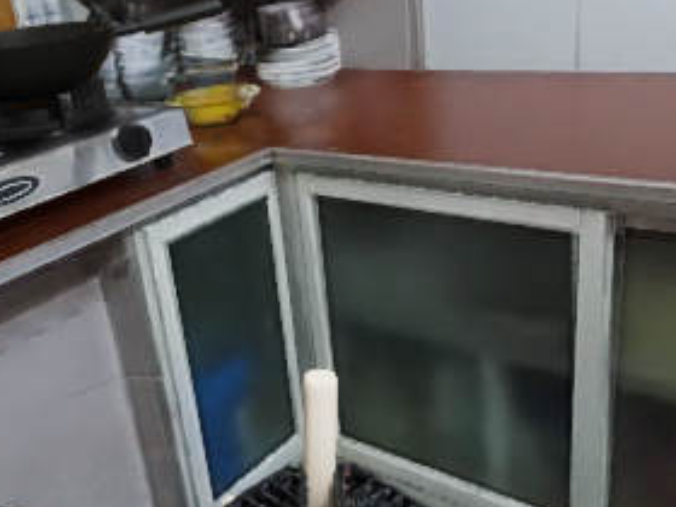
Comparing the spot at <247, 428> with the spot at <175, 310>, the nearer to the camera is the spot at <175, 310>.
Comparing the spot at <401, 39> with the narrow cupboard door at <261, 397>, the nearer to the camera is the narrow cupboard door at <261, 397>.
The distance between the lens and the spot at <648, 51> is 1.5 metres.
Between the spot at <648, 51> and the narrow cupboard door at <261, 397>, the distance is 1.0 metres.
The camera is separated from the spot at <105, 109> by 1.3 metres.
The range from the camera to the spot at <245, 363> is 1.4 metres.
